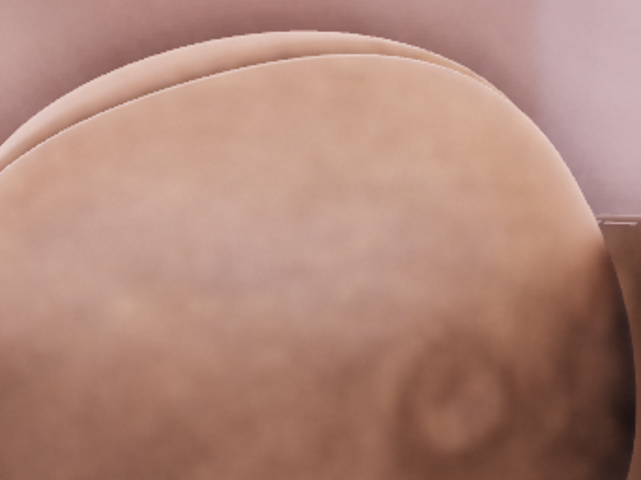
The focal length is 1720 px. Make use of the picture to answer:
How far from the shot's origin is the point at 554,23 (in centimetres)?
12.6

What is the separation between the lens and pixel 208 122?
0.304ft

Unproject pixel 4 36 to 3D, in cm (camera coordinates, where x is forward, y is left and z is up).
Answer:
(12.1, 2.2, 1.5)

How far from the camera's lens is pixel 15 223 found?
9.1cm

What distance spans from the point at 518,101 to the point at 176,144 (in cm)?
4.3

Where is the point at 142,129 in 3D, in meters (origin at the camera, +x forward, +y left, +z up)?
(0.093, 0.010, 0.006)

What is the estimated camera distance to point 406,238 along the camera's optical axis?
0.297ft

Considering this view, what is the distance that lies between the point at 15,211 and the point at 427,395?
0.024 m

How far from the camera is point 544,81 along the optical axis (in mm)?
127

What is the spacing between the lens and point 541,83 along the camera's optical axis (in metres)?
0.127

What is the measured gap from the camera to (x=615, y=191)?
0.131m

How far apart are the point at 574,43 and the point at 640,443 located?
34 mm

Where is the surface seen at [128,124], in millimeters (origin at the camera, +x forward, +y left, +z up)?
(94, 11, 6)

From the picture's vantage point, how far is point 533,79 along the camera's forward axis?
0.418ft

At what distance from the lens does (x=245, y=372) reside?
8.7 centimetres
